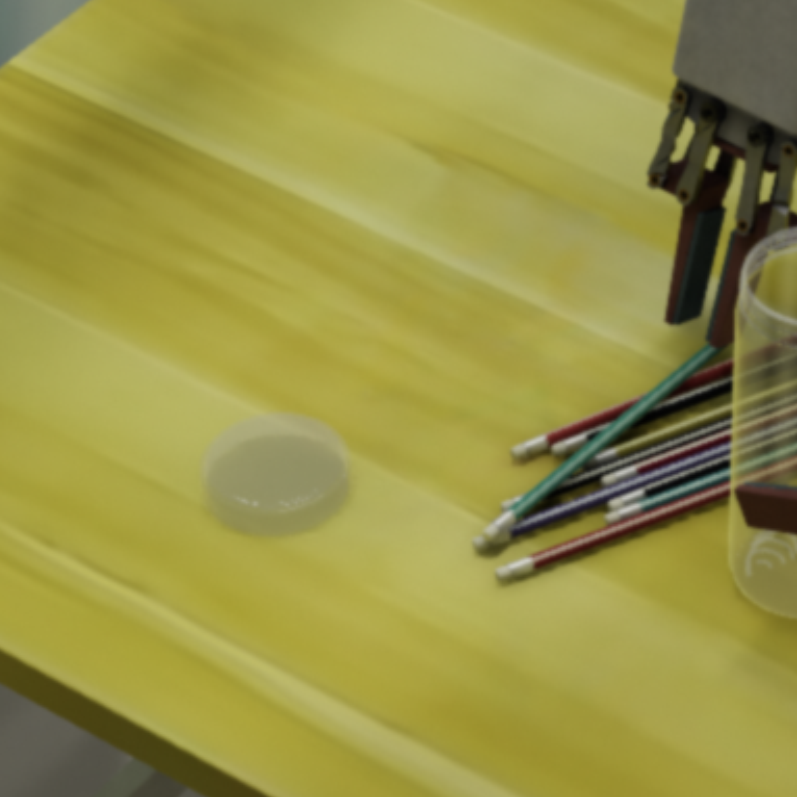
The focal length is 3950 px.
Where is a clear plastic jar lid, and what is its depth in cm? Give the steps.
Position in the image: (311, 469)
Opposite edges: (200, 474), (353, 474)
Size in pixels = 353 - 200 = 153 px
Physical size ≈ 7.2 cm
Depth = focal length * physical size / size in pixels = 3950 * 7.2 / 153 = 185.9 cm
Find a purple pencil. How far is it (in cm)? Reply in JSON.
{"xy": [673, 469], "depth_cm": 185.9}
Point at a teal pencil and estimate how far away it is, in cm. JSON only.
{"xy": [608, 438], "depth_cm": 186.8}
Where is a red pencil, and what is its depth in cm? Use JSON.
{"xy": [571, 546], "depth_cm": 182.0}
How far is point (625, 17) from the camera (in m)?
2.142
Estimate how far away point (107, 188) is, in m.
2.035
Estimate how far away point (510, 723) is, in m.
1.746
